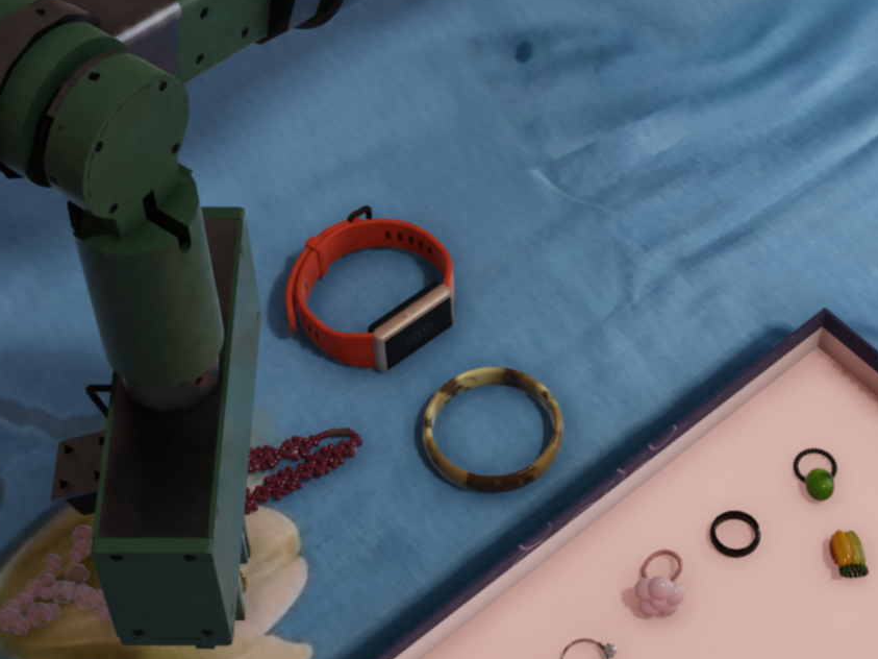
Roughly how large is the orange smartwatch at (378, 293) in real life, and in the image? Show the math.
Physical span ≈ 7.6 cm
Opposite edges: (300, 254), (448, 328)
Span in the image = √((448 - 300)² + (328 - 254)²) = 165 px
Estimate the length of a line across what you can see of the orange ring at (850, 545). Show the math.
Physical span ≈ 2.2 cm
Opposite edges: (839, 529), (855, 578)
Span in the image = √((855 - 839)² + (578 - 529)²) = 52 px
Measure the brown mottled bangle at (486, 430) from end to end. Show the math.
Physical span ≈ 6.2 cm
Opposite edges: (422, 430), (563, 430)
Span in the image = 563 - 422 = 141 px
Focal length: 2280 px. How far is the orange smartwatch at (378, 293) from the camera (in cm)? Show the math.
Depth = focal length × physical span / span in the image = 2280 × 7.6 / 165 = 105.0 cm
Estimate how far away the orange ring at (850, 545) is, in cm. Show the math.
Depth = focal length × physical span / span in the image = 2280 × 2.2 / 52 = 96.5 cm
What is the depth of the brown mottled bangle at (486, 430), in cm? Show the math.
Depth = focal length × physical span / span in the image = 2280 × 6.2 / 141 = 100.3 cm
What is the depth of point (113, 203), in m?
0.732
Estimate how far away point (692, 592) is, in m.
0.968
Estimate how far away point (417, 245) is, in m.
1.063
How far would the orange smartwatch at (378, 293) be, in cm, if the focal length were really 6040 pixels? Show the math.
Depth = focal length × physical span / span in the image = 6040 × 7.6 / 165 = 278.2 cm
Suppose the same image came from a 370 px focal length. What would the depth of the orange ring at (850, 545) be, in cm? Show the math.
Depth = focal length × physical span / span in the image = 370 × 2.2 / 52 = 15.7 cm
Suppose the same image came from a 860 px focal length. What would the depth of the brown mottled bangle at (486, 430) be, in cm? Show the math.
Depth = focal length × physical span / span in the image = 860 × 6.2 / 141 = 37.8 cm
